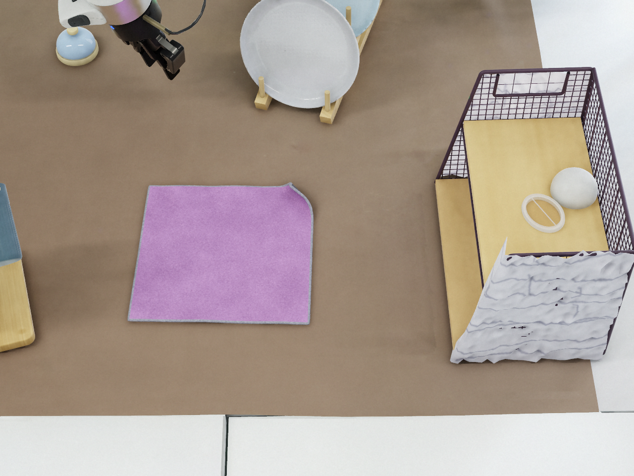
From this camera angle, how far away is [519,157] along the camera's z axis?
157.2cm

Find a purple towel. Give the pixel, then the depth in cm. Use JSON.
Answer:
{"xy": [213, 232], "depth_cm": 167.8}

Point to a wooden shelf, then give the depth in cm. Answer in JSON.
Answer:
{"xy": [520, 138], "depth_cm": 159.2}

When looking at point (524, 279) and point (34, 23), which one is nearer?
point (524, 279)

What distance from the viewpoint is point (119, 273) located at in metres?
1.641

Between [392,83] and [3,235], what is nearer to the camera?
[3,235]

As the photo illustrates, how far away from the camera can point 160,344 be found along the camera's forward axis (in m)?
1.570

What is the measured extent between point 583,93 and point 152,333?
65.9 cm

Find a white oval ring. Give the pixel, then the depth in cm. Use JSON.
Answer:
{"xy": [539, 214], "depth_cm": 150.5}

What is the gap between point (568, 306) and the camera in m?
1.445

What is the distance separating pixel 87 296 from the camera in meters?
1.619

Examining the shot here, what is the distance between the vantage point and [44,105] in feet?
6.037

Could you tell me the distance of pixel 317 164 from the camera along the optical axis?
175.5 centimetres

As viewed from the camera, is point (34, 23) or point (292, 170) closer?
point (292, 170)

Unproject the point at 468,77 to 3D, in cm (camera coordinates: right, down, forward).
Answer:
(23.7, -25.1, 185.7)

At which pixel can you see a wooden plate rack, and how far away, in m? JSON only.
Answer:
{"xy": [324, 115], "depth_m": 1.789}

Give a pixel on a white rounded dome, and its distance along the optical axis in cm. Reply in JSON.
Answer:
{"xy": [572, 189], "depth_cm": 150.5}

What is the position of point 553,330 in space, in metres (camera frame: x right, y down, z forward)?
(0.294, 0.115, 1.481)

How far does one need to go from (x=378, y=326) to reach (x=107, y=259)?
1.285 feet

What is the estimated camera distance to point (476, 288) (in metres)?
1.594

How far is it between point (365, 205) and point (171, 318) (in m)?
0.327

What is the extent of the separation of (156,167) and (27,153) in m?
0.199
